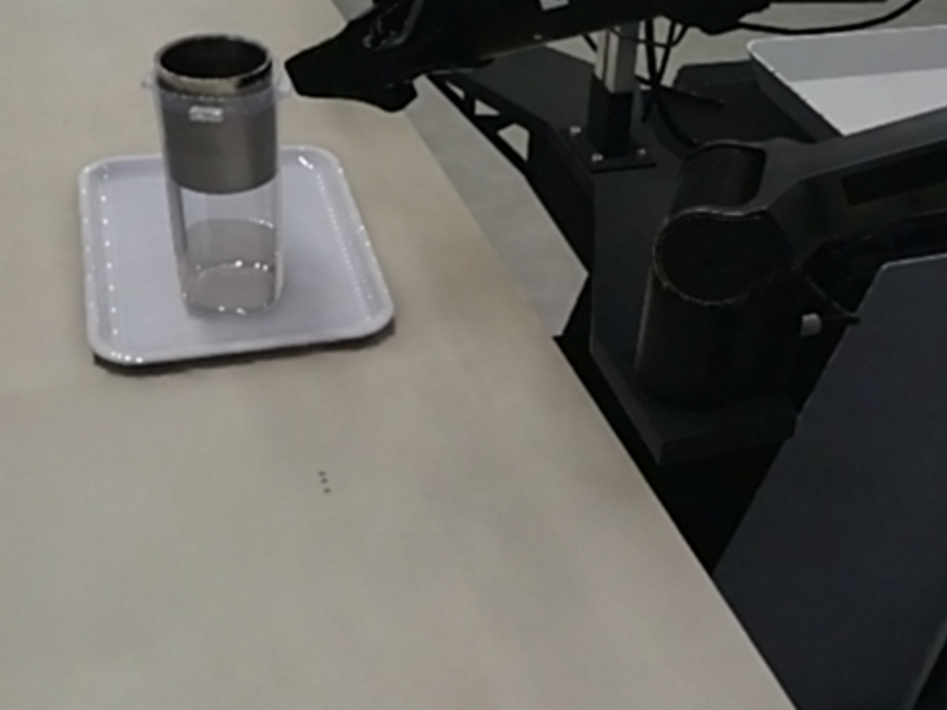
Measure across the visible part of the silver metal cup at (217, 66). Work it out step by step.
Real span ≈ 6.8 cm
Edge pixels: (153, 66), (271, 66)
Span in the image = 271 - 153 = 118 px
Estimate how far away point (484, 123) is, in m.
1.137
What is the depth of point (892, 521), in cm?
115.7
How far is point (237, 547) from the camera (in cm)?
67.3
